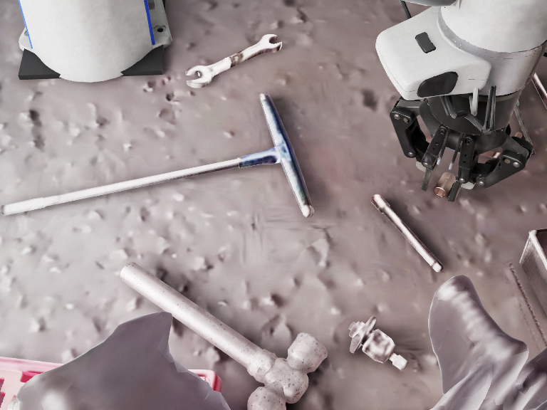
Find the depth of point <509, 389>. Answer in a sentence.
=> From the lens, point <509, 389> is about 0.297m away.
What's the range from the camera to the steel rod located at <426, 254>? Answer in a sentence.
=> The camera is separated from the steel rod located at <426, 254> by 0.675m.
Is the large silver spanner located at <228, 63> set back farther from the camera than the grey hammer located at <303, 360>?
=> Yes.
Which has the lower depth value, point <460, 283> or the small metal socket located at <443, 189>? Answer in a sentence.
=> Between the small metal socket located at <443, 189> and point <460, 283>, the nearer to the camera turns out to be point <460, 283>.
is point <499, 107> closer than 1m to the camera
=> Yes.
